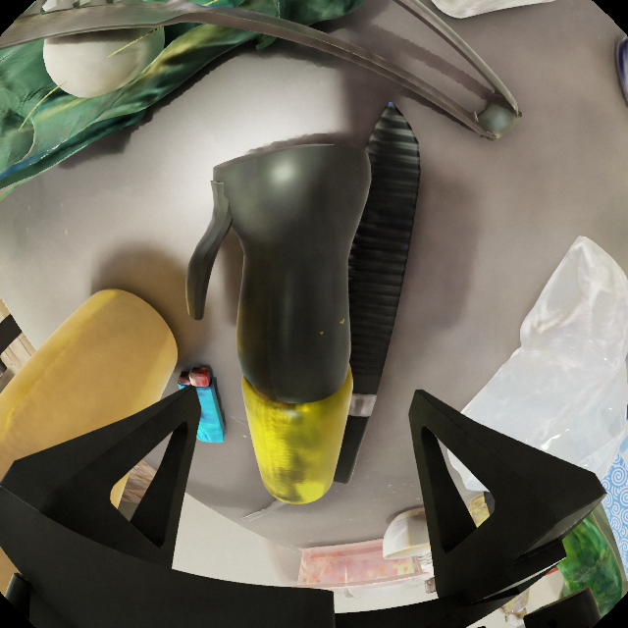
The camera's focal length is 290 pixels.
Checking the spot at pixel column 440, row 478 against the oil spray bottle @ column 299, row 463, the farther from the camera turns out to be the oil spray bottle @ column 299, row 463.
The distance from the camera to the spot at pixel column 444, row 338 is 7.0 inches.
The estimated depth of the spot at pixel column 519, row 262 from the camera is 5.8 inches.
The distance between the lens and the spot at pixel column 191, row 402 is 3.9 inches.
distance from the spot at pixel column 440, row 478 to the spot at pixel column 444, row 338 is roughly 4.4 inches
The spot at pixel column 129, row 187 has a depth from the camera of 4.8 inches.
